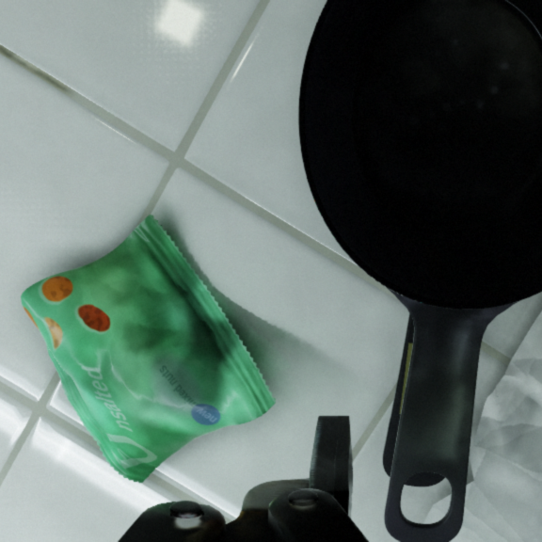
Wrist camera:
How much further along its pointing direction must the tool tip go to reach the level of the green wrapper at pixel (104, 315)?
83 millimeters
Could you tell me the side and height adjustment to line the gripper up with the green wrapper?
111 millimeters left, then 11 millimeters up
